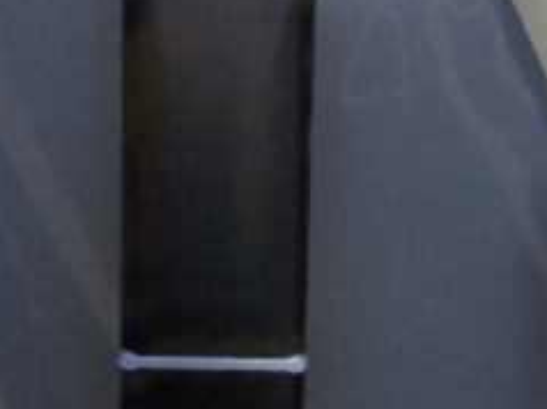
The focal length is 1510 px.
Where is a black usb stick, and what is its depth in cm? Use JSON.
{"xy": [230, 292], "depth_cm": 14.4}
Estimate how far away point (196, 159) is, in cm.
14.1
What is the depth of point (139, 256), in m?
0.143
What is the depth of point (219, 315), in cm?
14.4
